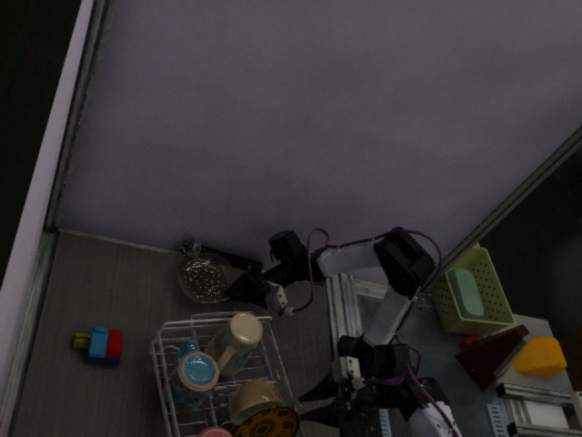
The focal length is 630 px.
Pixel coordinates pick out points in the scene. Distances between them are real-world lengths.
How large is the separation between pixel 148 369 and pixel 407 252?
617mm

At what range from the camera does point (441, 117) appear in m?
1.348

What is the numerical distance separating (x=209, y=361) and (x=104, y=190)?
487 mm

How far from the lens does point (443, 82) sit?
4.178 ft

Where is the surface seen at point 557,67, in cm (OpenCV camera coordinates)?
(53.8, -30.3, 126.4)

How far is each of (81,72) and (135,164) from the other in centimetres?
27.8

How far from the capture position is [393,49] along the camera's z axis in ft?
3.949

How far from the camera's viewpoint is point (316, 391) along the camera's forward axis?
1229 mm

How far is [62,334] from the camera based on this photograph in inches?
52.48

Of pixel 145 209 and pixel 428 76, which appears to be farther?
pixel 145 209

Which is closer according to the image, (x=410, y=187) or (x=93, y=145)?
(x=93, y=145)

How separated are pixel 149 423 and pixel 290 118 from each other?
0.697m

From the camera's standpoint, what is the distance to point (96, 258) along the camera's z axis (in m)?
1.482

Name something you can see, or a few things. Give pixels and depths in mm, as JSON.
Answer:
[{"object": "blue mug", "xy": [196, 387], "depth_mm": 1210}, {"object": "white wire dish rack", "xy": [162, 330], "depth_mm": 1306}, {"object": "cream mug", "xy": [228, 354], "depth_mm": 1302}, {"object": "dark reddish-brown block", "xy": [484, 368], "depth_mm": 1707}, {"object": "red block", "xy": [116, 342], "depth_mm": 1324}, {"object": "translucent plate", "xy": [208, 282], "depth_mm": 1536}]

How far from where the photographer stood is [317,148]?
1.396m

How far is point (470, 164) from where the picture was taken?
4.815ft

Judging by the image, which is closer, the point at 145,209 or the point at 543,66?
the point at 543,66

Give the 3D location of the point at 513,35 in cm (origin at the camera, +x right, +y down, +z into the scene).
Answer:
(42.5, -34.8, 119.7)
